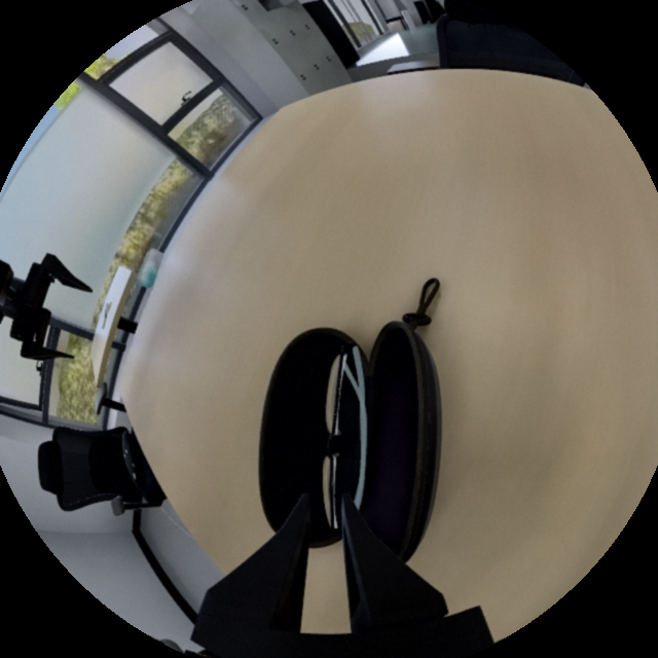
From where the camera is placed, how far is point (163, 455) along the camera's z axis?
0.288m

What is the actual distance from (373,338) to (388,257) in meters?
0.076

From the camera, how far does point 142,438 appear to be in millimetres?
338

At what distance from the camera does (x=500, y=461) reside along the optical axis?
12.0 centimetres

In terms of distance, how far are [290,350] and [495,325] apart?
14.8 cm

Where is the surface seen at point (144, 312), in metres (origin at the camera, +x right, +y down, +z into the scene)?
(-0.458, -0.042, 0.488)

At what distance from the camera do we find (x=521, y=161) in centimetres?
16.5

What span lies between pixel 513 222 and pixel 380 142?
22.3cm

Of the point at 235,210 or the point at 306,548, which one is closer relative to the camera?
the point at 306,548

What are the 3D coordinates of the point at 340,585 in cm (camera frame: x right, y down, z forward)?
(1.0, 22.3, 12.9)

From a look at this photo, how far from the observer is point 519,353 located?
13.5 centimetres

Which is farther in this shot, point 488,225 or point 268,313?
point 268,313

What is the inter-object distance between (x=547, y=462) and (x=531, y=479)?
0.054 feet

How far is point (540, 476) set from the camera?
100mm

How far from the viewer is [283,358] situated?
0.160 metres

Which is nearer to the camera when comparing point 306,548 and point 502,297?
point 306,548

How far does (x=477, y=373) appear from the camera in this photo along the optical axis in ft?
0.483
